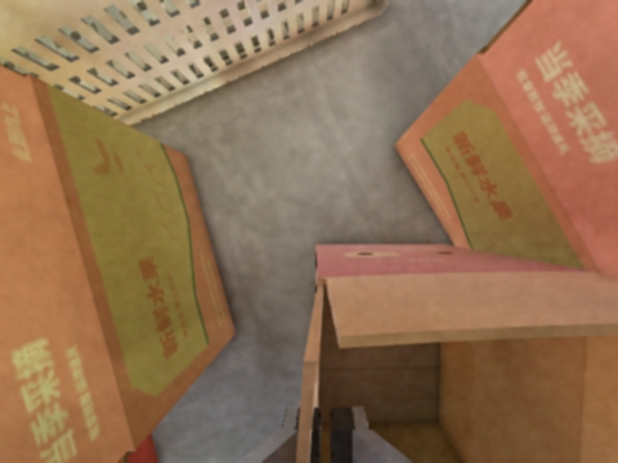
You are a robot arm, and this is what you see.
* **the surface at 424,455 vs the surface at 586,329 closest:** the surface at 586,329
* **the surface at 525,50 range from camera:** 0.132 meters
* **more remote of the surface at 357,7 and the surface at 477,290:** the surface at 357,7
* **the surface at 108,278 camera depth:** 0.201 meters
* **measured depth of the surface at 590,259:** 0.162 meters
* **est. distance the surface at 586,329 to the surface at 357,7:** 0.410 meters
